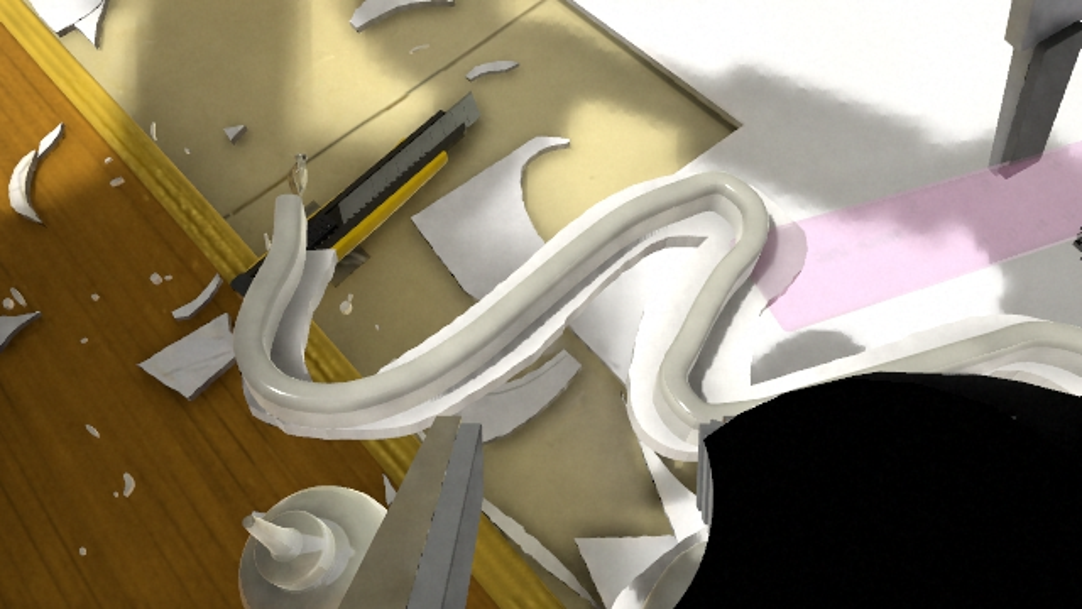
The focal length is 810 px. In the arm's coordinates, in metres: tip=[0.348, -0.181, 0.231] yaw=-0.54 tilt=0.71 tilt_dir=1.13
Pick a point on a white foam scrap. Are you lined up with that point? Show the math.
White foam scrap: pixel (176, 364)
Going straight down, the gripper lands: below the picture
Offset right in the picture: about -0.207 m
Offset up in the picture: about 0.133 m
Picture right, in the arm's axes = (cos(yaw), sin(yaw)) = (cos(-0.54), sin(-0.54)) = (0.858, -0.514)
Picture up, in the arm's axes = (-sin(yaw), cos(yaw)) = (0.514, 0.858)
Move = offset right * picture right + offset up * picture up = -0.207 * (0.858, -0.514) + 0.133 * (0.514, 0.858) = (-0.109, 0.221) m
New position = tip + move = (0.348, -0.181) + (-0.109, 0.221) = (0.239, 0.040) m
Distance to move = sqrt((-0.109)^2 + 0.221^2) = 0.246 m
Lined up (within 0.02 m)? 0.246 >= 0.02, so no
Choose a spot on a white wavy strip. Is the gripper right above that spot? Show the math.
White wavy strip: pixel (661, 384)
Going straight down, the gripper lands: below the picture
Offset right in the picture: about 0.014 m
Offset up in the picture: about 0.032 m
Picture right, in the arm's axes = (cos(yaw), sin(yaw)) = (cos(-0.54), sin(-0.54)) = (0.858, -0.514)
Picture up, in the arm's axes = (-sin(yaw), cos(yaw)) = (0.514, 0.858)
Move = offset right * picture right + offset up * picture up = 0.014 * (0.858, -0.514) + 0.032 * (0.514, 0.858) = (0.028, 0.020) m
New position = tip + move = (0.348, -0.181) + (0.028, 0.020) = (0.376, -0.161) m
Distance to move = sqrt(0.028^2 + 0.020^2) = 0.034 m
Lined up (within 0.02 m)? 0.034 >= 0.02, so no
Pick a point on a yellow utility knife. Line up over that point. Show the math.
Yellow utility knife: pixel (386, 190)
Going straight down, the gripper lands: below the picture
Offset right in the picture: about -0.109 m
Offset up in the picture: about 0.229 m
Picture right, in the arm's axes = (cos(yaw), sin(yaw)) = (cos(-0.54), sin(-0.54)) = (0.858, -0.514)
Picture up, in the arm's axes = (-sin(yaw), cos(yaw)) = (0.514, 0.858)
Move = offset right * picture right + offset up * picture up = -0.109 * (0.858, -0.514) + 0.229 * (0.514, 0.858) = (0.024, 0.253) m
New position = tip + move = (0.348, -0.181) + (0.024, 0.253) = (0.372, 0.072) m
Distance to move = sqrt(0.024^2 + 0.253^2) = 0.254 m
Lined up to begin with (within 0.02 m)? 0.254 >= 0.02, so no
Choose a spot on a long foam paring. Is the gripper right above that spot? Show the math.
Long foam paring: pixel (513, 532)
Going straight down, the gripper lands: below the picture
Offset right in the picture: about -0.040 m
Offset up in the picture: about 0.049 m
Picture right, in the arm's axes = (cos(yaw), sin(yaw)) = (cos(-0.54), sin(-0.54)) = (0.858, -0.514)
Picture up, in the arm's axes = (-sin(yaw), cos(yaw)) = (0.514, 0.858)
Move = offset right * picture right + offset up * picture up = -0.040 * (0.858, -0.514) + 0.049 * (0.514, 0.858) = (-0.009, 0.063) m
New position = tip + move = (0.348, -0.181) + (-0.009, 0.063) = (0.339, -0.118) m
Distance to move = sqrt((-0.009)^2 + 0.063^2) = 0.064 m
Lined up (within 0.02 m)? 0.064 >= 0.02, so no
